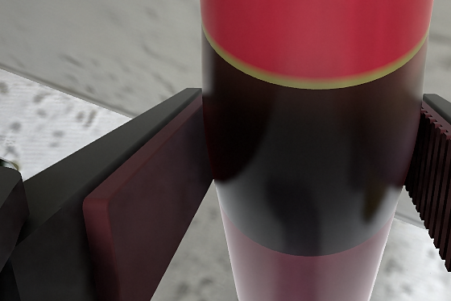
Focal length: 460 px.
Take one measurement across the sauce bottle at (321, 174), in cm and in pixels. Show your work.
Actual size ≈ 4.2 cm
Opposite edges: (212, 174), (406, 174)
Size in the image = 406 − 212 = 194 px
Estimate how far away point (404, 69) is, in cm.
7.6
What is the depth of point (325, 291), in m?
0.130
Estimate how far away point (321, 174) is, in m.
0.086
